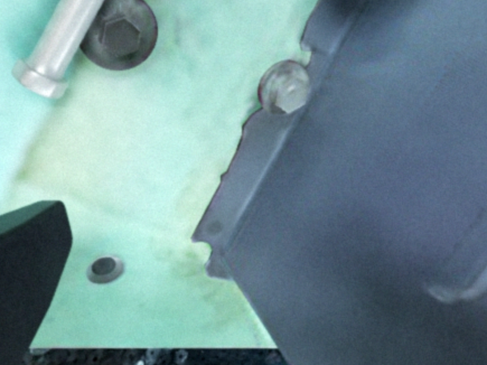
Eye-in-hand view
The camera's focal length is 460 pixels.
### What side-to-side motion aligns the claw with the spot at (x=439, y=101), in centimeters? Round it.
Right: 7 cm.

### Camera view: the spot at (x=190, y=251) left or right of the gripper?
Left.

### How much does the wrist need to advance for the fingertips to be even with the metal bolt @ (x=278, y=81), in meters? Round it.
About 0.13 m.

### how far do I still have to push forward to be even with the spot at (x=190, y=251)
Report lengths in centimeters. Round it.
About 13 cm.

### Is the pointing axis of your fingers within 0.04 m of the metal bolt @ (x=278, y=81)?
Yes.

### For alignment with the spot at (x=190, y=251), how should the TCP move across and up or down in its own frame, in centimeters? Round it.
Left: 4 cm / down: 12 cm.

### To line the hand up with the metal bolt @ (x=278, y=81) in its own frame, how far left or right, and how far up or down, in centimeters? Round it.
Right: 1 cm / down: 2 cm.

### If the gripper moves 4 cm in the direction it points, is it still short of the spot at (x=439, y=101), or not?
Yes.

